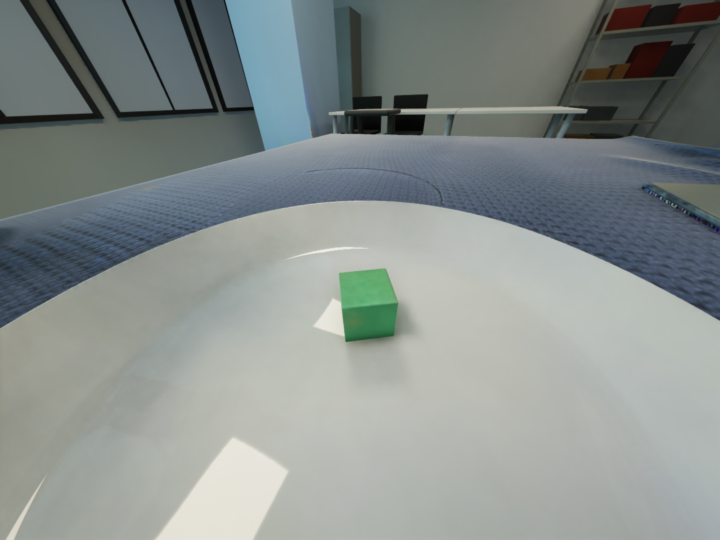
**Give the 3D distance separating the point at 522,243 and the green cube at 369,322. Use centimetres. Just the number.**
10.0

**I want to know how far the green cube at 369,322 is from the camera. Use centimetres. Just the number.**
7.8

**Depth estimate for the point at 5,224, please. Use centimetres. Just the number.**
19.1

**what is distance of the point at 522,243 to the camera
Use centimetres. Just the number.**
11.7

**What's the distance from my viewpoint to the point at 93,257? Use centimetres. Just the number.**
14.5

